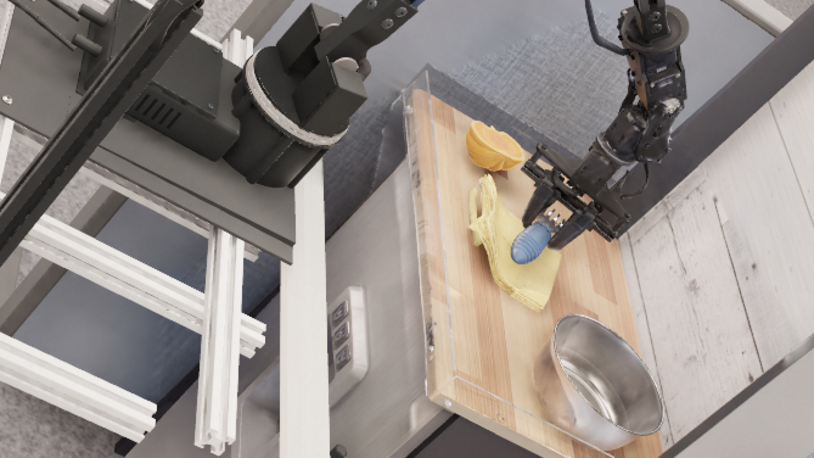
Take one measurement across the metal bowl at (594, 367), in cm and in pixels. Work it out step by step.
Actual span ≈ 11.8 cm
Opposite edges: (540, 349), (661, 426)
Apparent span = √((661 − 540)² + (426 − 349)²) = 143 px
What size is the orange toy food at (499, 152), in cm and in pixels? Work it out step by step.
Actual span ≈ 5.6 cm
Opposite edges: (466, 136), (520, 163)
Apparent span = √((520 − 466)² + (163 − 136)²) = 60 px
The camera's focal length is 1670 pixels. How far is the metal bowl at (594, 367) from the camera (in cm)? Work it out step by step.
Depth = focal length × actual span ÷ apparent span = 1670 × 11.8 ÷ 143 = 137.8 cm
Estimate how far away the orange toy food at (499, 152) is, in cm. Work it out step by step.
Depth = focal length × actual span ÷ apparent span = 1670 × 5.6 ÷ 60 = 155.9 cm
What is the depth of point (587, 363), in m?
1.425
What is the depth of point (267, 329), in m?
1.661
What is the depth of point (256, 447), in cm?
157.2
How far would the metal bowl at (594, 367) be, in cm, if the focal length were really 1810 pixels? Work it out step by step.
Depth = focal length × actual span ÷ apparent span = 1810 × 11.8 ÷ 143 = 149.4 cm
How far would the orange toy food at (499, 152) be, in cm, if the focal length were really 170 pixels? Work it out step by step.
Depth = focal length × actual span ÷ apparent span = 170 × 5.6 ÷ 60 = 15.9 cm
